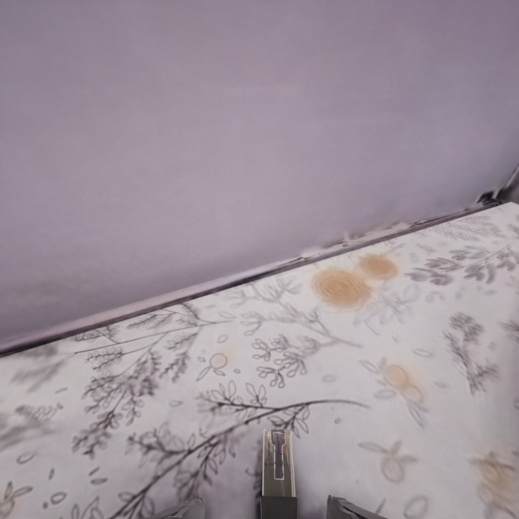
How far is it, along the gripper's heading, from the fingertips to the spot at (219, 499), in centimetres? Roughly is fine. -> 1 cm.
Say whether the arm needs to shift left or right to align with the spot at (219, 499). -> Left.
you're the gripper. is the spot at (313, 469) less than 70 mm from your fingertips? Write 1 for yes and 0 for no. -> 1
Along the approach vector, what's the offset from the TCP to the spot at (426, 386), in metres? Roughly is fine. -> 0.05 m.
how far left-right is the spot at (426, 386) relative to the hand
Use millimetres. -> Right: 83 mm.
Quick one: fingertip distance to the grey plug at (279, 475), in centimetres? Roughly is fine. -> 1 cm.
